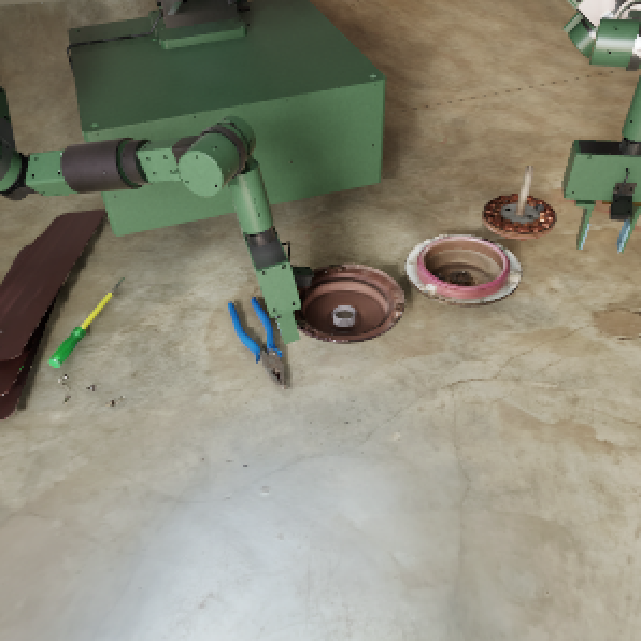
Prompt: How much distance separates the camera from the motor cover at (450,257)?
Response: 113.5 centimetres

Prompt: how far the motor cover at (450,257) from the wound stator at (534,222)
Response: 16.7 centimetres

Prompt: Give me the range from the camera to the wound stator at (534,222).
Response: 114.7 centimetres

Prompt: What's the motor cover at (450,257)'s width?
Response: 19.3 centimetres

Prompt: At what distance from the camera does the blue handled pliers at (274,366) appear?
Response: 96.9 centimetres

